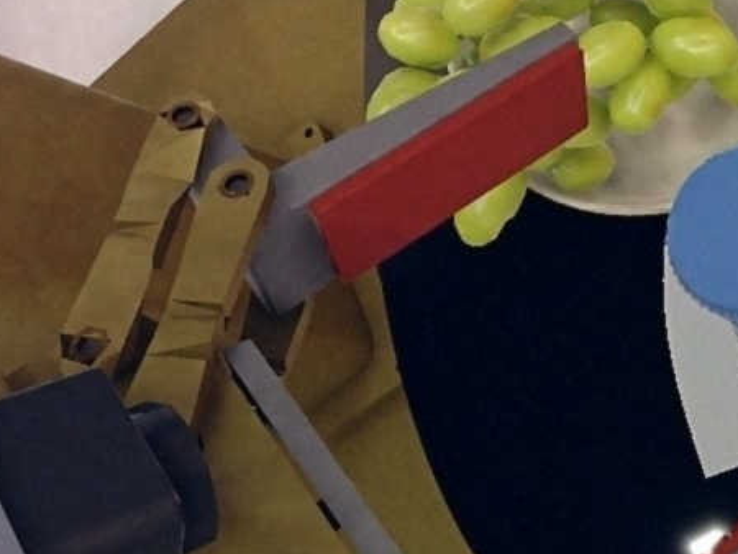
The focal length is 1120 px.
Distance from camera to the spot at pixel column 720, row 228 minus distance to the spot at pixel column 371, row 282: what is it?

-17.7 inches.

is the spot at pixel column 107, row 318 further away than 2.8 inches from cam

Yes.

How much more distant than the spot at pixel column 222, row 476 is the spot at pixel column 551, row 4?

9.9 inches.

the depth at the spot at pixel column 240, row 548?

6.1 inches.

